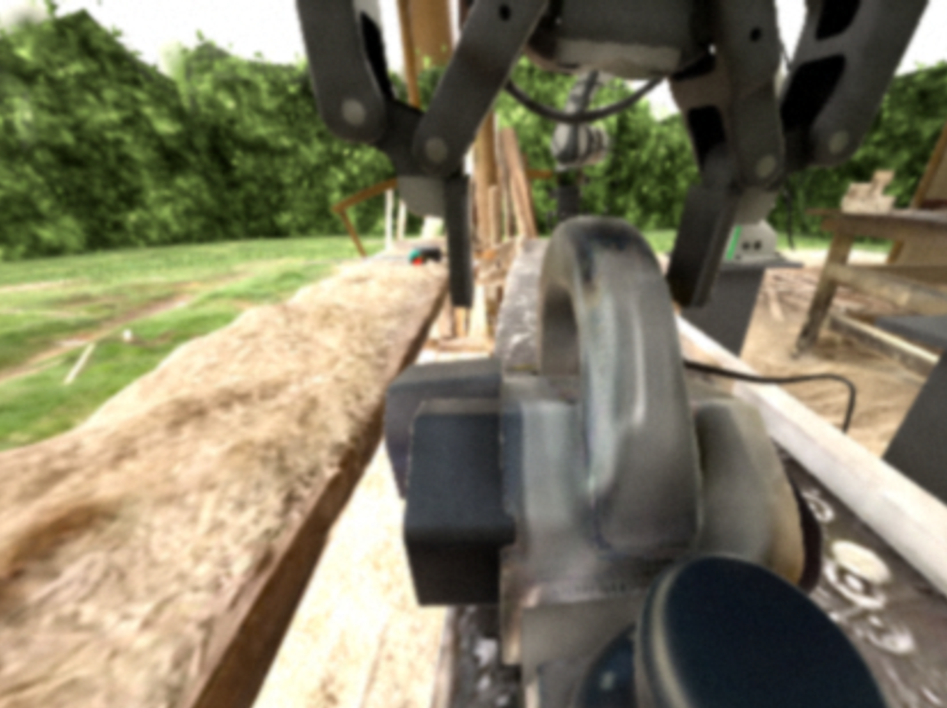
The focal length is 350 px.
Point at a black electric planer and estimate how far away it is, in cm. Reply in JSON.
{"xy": [684, 509], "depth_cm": 10.5}
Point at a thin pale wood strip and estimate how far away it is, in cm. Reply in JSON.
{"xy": [874, 493], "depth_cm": 19.0}
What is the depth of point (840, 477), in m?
0.21
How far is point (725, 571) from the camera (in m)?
0.07
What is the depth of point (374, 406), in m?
0.32
